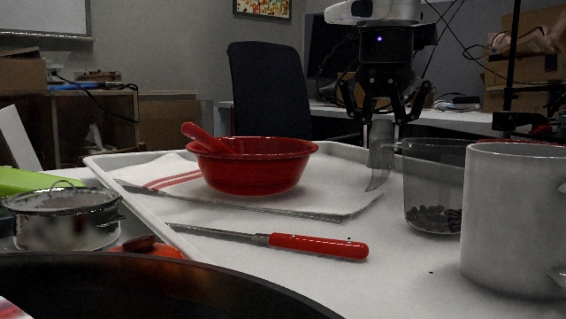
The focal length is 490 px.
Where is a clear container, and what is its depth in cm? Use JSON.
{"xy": [440, 184], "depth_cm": 43.6}
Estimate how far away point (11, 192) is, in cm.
49.3
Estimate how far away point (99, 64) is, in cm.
234.8
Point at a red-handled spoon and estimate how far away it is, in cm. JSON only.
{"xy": [188, 130], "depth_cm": 50.1}
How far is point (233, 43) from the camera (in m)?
1.935
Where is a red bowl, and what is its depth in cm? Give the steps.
Position in the image: (275, 156)
Edges: (199, 166), (305, 166)
Span in the image = 305 - 199 = 106 px
Physical span ≈ 12.7 cm
Depth = focal length * physical span / span in the image = 490 * 12.7 / 106 = 58.7 cm
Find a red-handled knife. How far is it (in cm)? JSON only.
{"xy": [323, 247], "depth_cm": 40.3}
